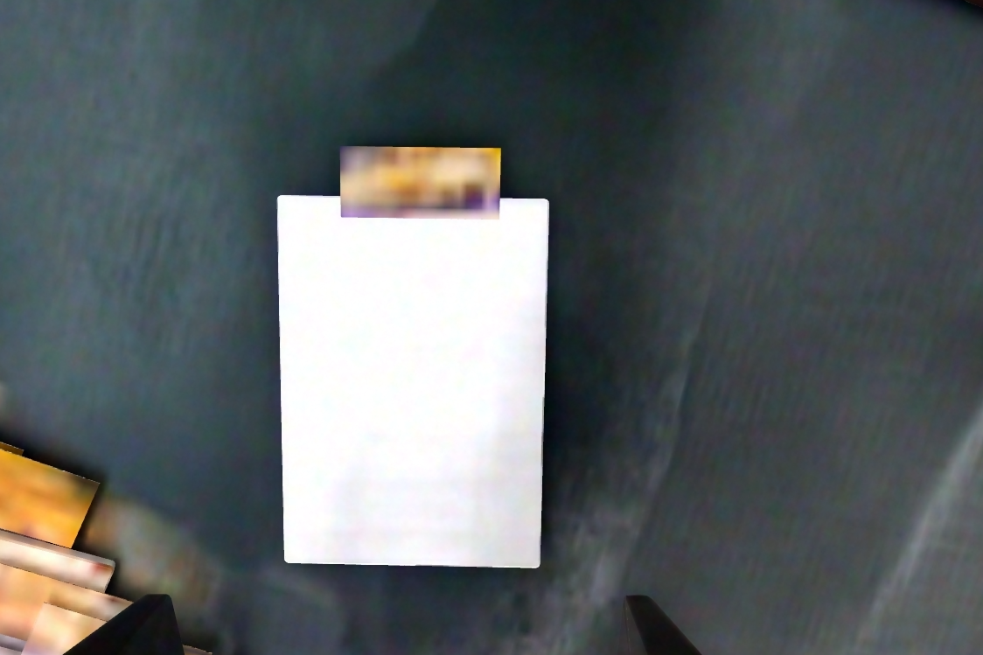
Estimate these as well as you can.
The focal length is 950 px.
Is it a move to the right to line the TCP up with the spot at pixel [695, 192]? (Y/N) Y.
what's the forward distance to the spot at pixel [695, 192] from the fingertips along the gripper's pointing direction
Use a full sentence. For the fingertips to be even with the spot at pixel [695, 192], the arm must advance 5.5 cm.
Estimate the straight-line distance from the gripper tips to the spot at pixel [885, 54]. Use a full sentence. Distance from the claw tips to the spot at pixel [885, 54] is estimated at 11.0 cm.
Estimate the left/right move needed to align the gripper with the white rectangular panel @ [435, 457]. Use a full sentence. The TCP must translate sideways to align with the white rectangular panel @ [435, 457], by 0.3 cm to the right.
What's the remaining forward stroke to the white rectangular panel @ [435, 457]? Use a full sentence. The forward offset of the white rectangular panel @ [435, 457] from the gripper's fingertips along the gripper's pointing direction is 3.7 cm.
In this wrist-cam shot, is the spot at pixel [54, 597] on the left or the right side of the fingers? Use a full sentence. In the photo, the spot at pixel [54, 597] is found to the left of the gripper.
